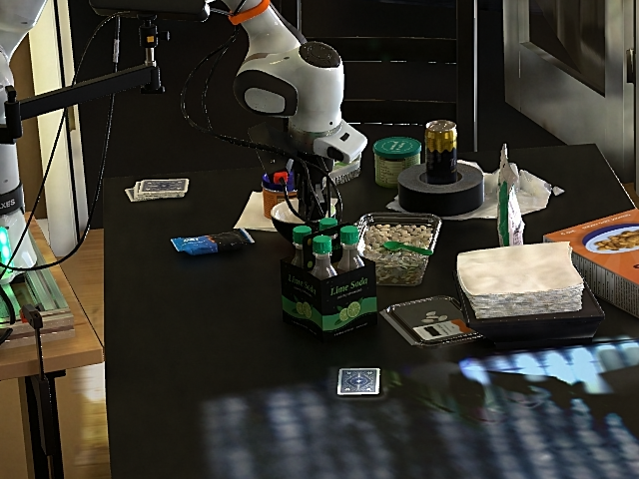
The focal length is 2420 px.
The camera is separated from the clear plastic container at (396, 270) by 4.05 m.
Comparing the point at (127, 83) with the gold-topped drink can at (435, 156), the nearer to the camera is the point at (127, 83).
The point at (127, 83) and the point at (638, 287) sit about 0.95 m from each other.
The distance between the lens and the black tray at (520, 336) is 3.82 m.
